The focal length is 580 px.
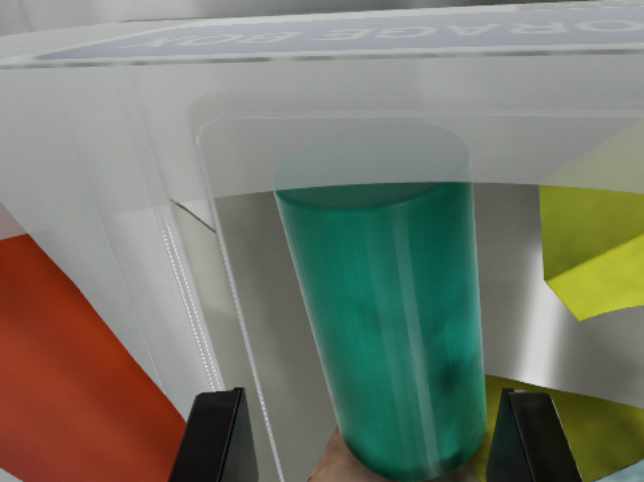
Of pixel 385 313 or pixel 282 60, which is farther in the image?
pixel 385 313

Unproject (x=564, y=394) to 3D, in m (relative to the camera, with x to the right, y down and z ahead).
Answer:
(0.052, 0.033, 0.122)

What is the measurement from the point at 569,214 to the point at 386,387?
3.9 centimetres

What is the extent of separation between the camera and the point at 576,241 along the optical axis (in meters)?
0.08

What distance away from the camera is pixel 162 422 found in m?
0.12

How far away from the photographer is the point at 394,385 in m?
0.09

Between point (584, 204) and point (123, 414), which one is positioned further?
point (123, 414)

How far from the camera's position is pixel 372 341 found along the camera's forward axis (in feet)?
0.29

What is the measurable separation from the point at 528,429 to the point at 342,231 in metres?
0.04

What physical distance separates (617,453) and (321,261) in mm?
74

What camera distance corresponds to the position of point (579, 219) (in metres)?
0.08

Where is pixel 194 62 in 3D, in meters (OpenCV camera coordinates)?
(-0.009, -0.013, 0.043)

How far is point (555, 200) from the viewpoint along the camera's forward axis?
0.09 m

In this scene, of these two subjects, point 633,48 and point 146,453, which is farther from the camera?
point 146,453

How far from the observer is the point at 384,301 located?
83 millimetres

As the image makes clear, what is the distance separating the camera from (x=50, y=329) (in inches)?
3.52

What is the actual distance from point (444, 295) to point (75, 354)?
5.9cm
